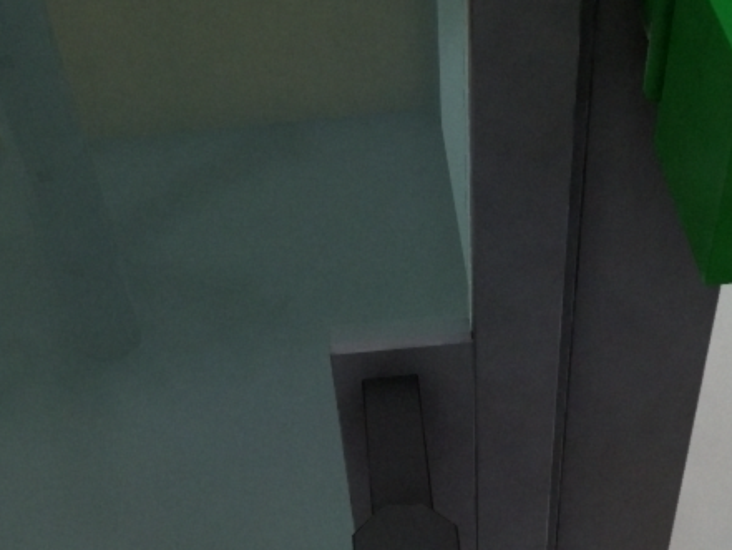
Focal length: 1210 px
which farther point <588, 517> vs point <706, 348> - point <588, 517>
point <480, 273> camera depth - 6.2 inches
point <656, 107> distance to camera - 5.8 inches
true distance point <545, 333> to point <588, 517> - 2.3 inches
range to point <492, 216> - 5.9 inches
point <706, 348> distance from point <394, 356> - 1.9 inches
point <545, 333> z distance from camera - 6.5 inches
